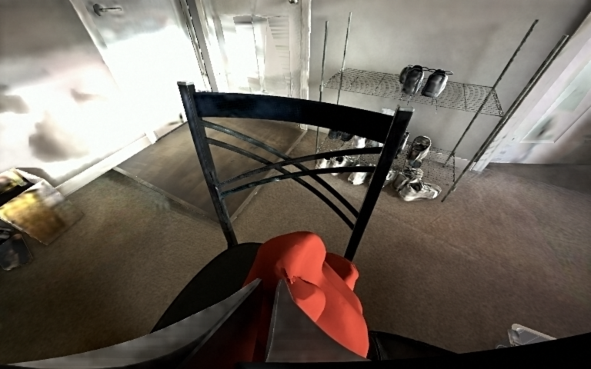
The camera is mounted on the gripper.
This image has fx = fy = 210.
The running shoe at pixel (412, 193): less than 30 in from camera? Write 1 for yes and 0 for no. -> 0
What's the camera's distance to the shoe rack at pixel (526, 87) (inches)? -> 34.3 in
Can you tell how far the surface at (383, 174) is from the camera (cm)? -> 41.3 cm
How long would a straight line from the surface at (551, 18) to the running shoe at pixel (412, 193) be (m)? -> 1.041 m
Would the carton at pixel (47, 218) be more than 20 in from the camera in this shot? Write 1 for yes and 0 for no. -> 1
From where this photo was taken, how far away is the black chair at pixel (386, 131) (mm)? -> 382 mm
